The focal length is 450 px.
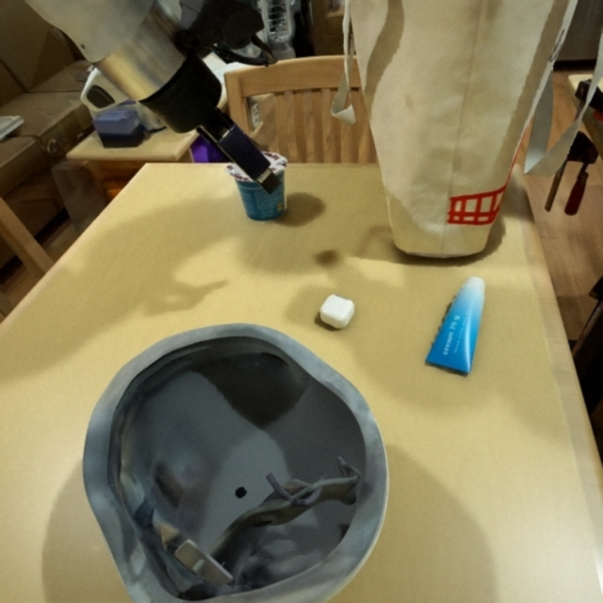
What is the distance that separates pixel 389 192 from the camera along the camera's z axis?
0.61 metres

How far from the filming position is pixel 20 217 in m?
2.05

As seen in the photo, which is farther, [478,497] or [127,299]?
[127,299]

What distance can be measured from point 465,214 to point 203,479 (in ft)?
1.45

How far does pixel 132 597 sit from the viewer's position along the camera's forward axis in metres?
0.28

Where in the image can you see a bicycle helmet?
[221,489]

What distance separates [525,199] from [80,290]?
71.8cm

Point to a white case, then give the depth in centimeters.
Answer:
(334, 314), 55.8 centimeters

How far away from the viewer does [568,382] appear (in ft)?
1.57

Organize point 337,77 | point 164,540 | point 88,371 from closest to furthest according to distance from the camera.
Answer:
point 164,540
point 88,371
point 337,77

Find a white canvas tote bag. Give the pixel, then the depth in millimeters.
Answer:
[484, 89], 485 millimeters

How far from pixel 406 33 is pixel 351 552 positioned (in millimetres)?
518

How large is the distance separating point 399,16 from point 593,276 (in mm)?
1525

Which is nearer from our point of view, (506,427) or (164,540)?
(164,540)

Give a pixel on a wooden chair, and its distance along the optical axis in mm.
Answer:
(301, 79), 1056 mm

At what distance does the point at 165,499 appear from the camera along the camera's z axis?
1.273ft

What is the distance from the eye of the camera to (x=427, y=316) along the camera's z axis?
22.39 inches

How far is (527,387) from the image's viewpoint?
1.577 feet

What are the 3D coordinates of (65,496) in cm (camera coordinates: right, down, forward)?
(-23.6, 19.5, 44.7)

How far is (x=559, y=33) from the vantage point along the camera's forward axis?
47.2cm

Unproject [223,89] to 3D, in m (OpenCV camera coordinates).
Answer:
(-0.385, -1.047, 2.210)
